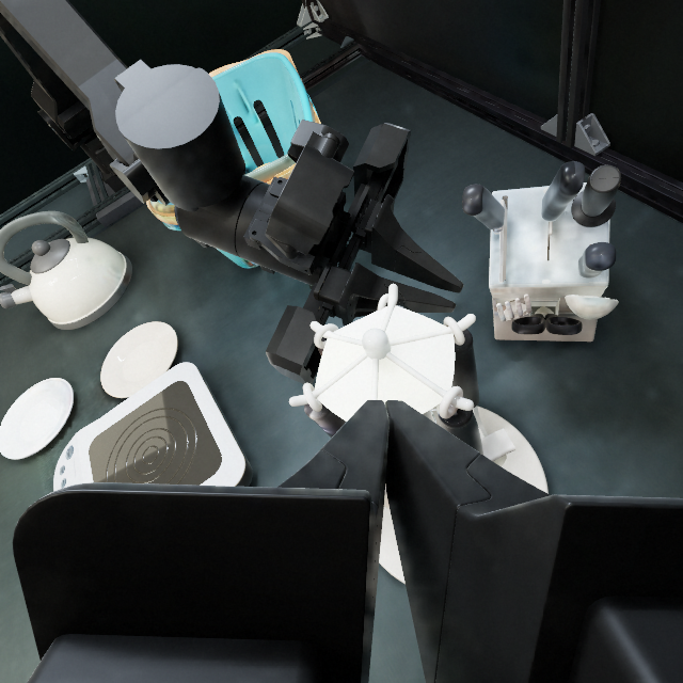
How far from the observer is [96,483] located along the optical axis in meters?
0.04

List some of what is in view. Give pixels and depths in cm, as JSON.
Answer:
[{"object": "scissors", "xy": [558, 328], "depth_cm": 30.3}, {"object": "kitchen knife", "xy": [572, 179], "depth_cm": 23.4}, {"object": "sharpening steel", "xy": [599, 189], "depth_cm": 23.5}, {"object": "white plate", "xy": [42, 411], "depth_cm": 53.1}, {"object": "kettle lid", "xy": [53, 257], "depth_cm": 56.5}]

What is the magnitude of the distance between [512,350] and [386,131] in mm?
201

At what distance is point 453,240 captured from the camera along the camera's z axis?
0.48 m

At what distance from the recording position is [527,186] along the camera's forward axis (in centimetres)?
48.4

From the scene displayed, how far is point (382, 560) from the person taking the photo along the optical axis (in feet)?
1.07

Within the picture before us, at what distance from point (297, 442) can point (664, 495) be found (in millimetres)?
270

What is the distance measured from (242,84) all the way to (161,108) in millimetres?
380

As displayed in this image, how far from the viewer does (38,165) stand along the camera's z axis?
2.681 feet

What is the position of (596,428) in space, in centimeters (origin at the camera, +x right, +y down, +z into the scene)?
(18.4, 6.3, 33.6)

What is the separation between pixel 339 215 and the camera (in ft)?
1.04

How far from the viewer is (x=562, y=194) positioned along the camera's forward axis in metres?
0.24

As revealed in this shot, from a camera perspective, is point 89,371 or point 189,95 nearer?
point 189,95

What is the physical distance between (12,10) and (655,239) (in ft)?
1.72

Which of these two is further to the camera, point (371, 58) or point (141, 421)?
point (371, 58)

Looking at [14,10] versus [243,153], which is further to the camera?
[243,153]

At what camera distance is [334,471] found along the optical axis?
0.223ft

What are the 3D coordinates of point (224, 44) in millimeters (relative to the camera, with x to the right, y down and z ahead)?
(-205, -522, 817)
